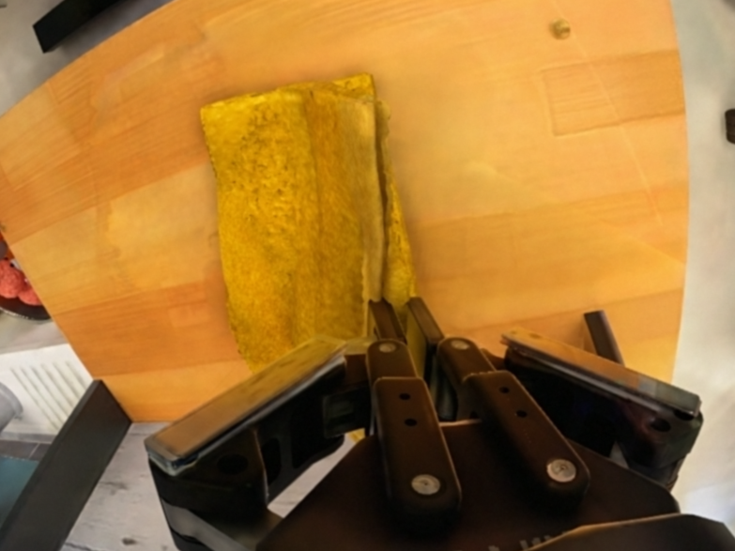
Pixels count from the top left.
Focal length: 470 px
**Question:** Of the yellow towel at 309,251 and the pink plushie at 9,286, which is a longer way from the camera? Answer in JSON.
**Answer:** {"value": "pink plushie"}

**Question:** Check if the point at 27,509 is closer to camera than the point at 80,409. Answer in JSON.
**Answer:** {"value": true}

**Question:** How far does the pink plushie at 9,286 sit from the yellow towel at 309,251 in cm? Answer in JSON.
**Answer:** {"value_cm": 29.6}

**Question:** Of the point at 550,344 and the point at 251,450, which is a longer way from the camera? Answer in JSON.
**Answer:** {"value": "point at 550,344"}

